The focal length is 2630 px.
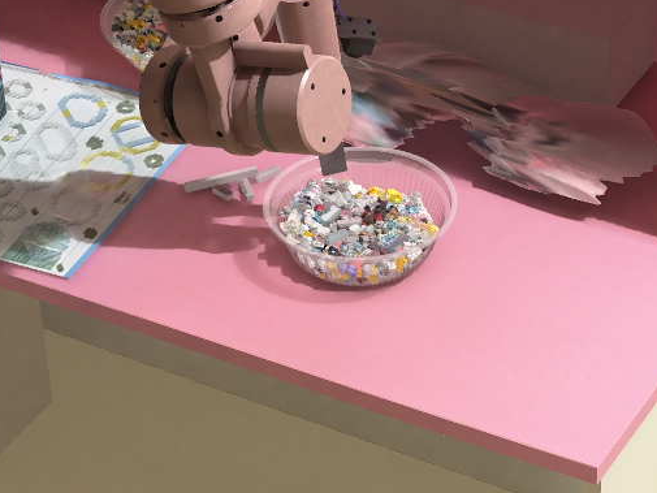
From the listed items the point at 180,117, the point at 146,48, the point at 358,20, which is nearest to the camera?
the point at 180,117

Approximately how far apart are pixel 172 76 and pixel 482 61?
25.62 inches

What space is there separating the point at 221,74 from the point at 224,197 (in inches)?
21.07

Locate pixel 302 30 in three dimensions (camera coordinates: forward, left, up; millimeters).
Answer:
(1994, 20, 164)

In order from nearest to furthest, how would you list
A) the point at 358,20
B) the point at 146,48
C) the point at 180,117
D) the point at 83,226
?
1. the point at 180,117
2. the point at 358,20
3. the point at 83,226
4. the point at 146,48

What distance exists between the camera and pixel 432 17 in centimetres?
235.7

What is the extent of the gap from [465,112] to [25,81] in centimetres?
41.7

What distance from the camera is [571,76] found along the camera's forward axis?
2.312 meters

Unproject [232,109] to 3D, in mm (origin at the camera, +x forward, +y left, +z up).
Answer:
(1719, 63, 89)

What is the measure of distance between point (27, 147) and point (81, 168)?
0.061 meters

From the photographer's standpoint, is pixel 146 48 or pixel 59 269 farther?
pixel 146 48

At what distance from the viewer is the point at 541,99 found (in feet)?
7.446

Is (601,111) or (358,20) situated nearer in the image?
(358,20)

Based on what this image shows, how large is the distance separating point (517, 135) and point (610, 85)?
0.416ft

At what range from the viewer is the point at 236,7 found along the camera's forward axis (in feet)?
5.498

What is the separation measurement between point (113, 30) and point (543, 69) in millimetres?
388

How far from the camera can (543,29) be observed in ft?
7.546

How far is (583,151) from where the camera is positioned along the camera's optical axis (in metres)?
2.204

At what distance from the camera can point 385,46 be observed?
91.97 inches

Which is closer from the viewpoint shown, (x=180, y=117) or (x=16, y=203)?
(x=180, y=117)

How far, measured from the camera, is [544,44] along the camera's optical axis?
2.309 meters

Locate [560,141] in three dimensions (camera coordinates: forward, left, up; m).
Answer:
(2.217, -0.195, 0.089)

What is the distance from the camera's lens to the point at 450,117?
7.457ft
